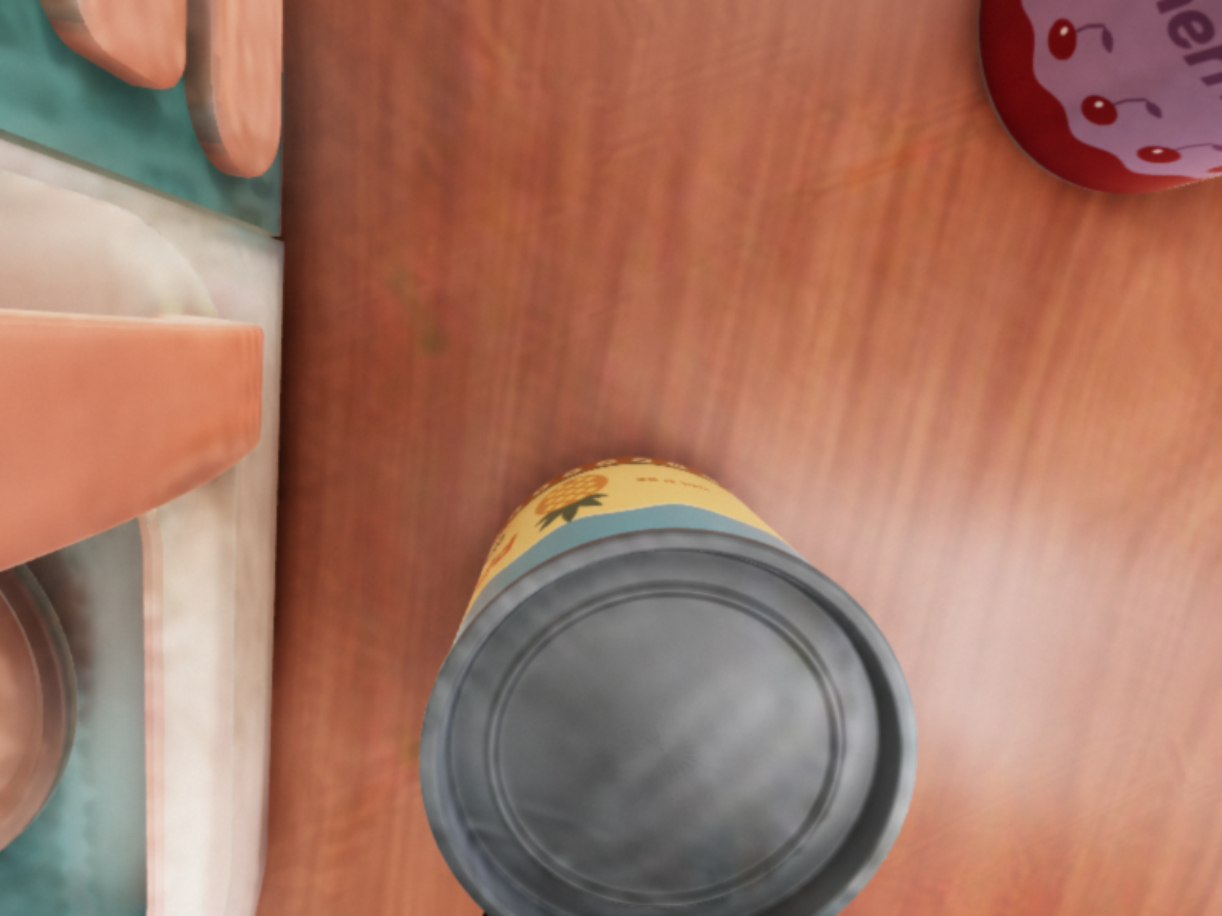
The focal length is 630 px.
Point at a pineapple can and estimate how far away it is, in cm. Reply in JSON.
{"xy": [623, 806], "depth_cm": 8.7}
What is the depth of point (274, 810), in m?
0.145
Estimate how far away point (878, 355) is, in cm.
12.7
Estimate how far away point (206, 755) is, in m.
0.114
